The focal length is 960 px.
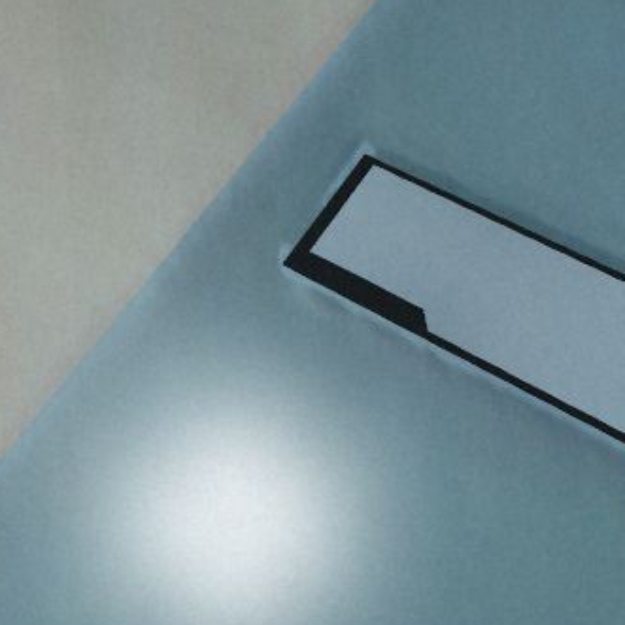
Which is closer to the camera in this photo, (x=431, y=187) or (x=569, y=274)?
(x=569, y=274)

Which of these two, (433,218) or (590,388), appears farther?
(433,218)

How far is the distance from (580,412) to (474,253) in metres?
0.125

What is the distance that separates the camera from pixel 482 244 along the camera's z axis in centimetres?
61.2

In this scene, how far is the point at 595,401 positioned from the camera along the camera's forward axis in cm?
55.1

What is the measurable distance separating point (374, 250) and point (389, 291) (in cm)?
3.3

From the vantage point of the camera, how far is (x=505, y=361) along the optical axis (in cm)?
57.0

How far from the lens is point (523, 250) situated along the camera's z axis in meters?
0.606

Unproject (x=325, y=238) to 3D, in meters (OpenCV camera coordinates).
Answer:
(0.009, -0.048, 0.628)

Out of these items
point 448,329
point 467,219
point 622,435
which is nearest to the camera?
point 622,435

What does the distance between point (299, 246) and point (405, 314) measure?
0.284 feet

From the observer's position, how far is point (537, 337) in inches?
22.66

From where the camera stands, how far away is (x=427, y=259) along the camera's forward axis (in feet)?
2.005

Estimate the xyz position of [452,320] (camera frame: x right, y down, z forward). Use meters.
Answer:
(0.087, 0.005, 0.588)

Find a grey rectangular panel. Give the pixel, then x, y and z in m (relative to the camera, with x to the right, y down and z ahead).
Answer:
[582,320], at (0.166, 0.005, 0.578)

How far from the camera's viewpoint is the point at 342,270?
0.615 m

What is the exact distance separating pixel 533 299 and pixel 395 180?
0.420 ft

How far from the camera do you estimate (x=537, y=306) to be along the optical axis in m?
0.586
